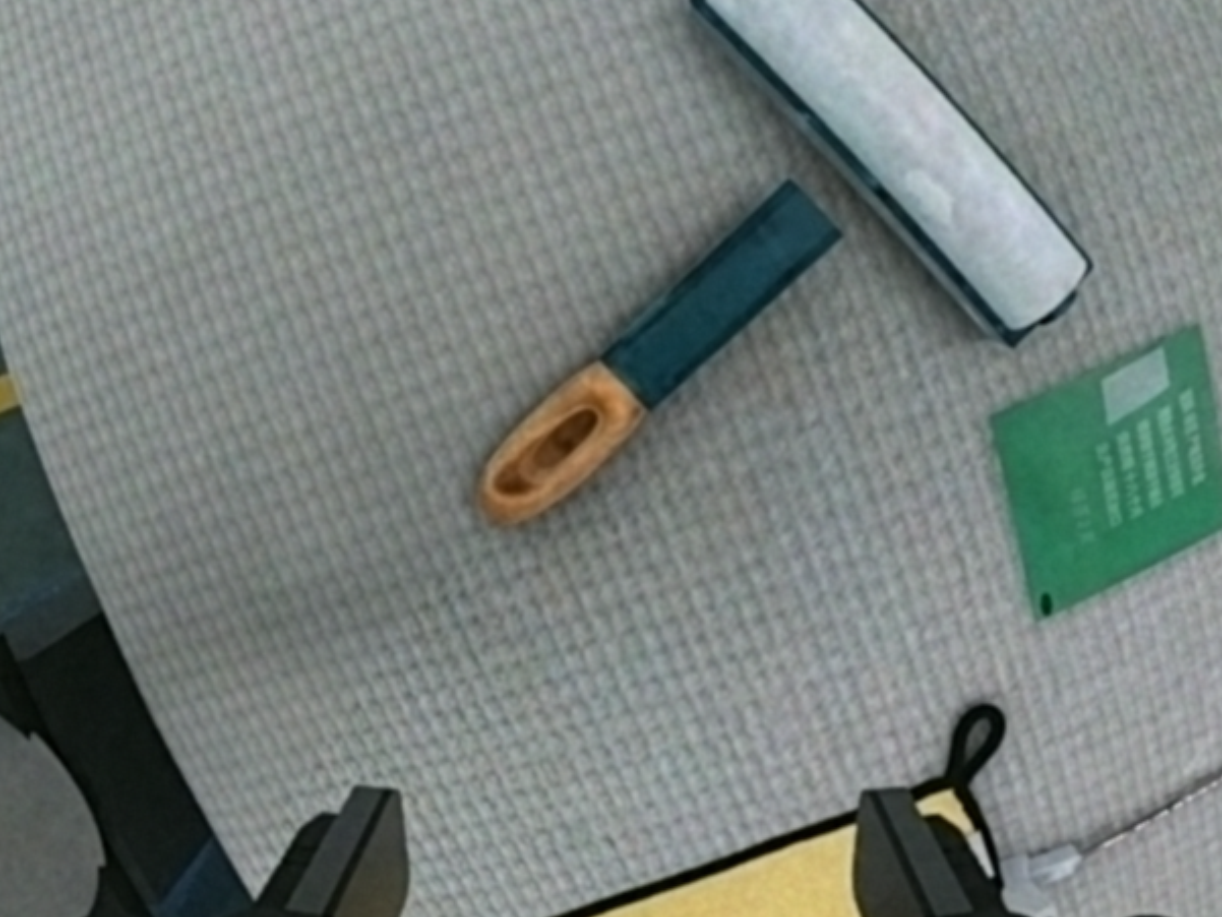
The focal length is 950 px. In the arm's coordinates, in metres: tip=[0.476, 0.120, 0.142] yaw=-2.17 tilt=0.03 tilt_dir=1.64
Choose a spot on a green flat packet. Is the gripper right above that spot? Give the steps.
Green flat packet: pixel (1078, 486)
Spot straight below the gripper: (645, 510)
Offset right in the image ~ 0.168 m
Offset up in the image ~ 0.006 m
Image right, in the arm's axes = (cos(yaw), sin(yaw)) = (cos(-2.17), sin(-2.17)) = (-0.564, -0.826)
Image up, in the arm's axes = (-sin(yaw), cos(yaw)) = (0.826, -0.564)
Move = offset right * image right + offset up * image up = 0.168 * (-0.564, -0.826) + 0.006 * (0.826, -0.564) = (-0.090, -0.142) m
Goal = tip + move = (0.476, 0.120) + (-0.090, -0.142) = (0.386, -0.022) m
Distance to move = sqrt((-0.090)**2 + (-0.142)**2) = 0.168 m
Lined up (within 0.02 m)? 0.168 >= 0.02, so no
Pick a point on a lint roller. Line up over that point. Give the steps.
Lint roller: pixel (863, 64)
Spot straight below the gripper: (645, 510)
Offset right in the image ~ 0.069 m
Offset up in the image ~ 0.154 m
Image right, in the arm's axes = (cos(yaw), sin(yaw)) = (cos(-2.17), sin(-2.17)) = (-0.564, -0.826)
Image up, in the arm's axes = (-sin(yaw), cos(yaw)) = (0.826, -0.564)
Move = offset right * image right + offset up * image up = 0.069 * (-0.564, -0.826) + 0.154 * (0.826, -0.564) = (0.088, -0.144) m
Goal = tip + move = (0.476, 0.120) + (0.088, -0.144) = (0.564, -0.024) m
Distance to move = sqrt(0.088**2 + (-0.144)**2) = 0.169 m
Lined up already (within 0.02 m)? 0.169 >= 0.02, so no
